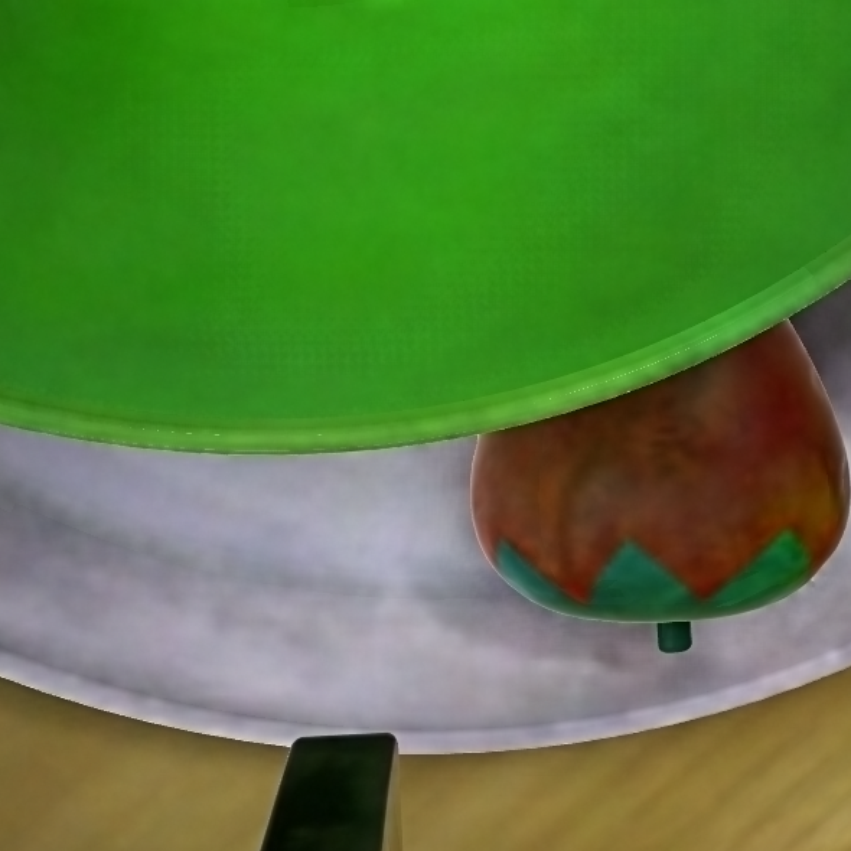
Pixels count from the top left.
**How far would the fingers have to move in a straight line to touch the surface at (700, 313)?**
4.0 cm

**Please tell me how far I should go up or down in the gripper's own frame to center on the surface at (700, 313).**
up: 3.1 cm

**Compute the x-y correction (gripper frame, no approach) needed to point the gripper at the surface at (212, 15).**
left: 5.2 cm; up: 5.0 cm

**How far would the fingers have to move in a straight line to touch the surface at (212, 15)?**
10.2 cm

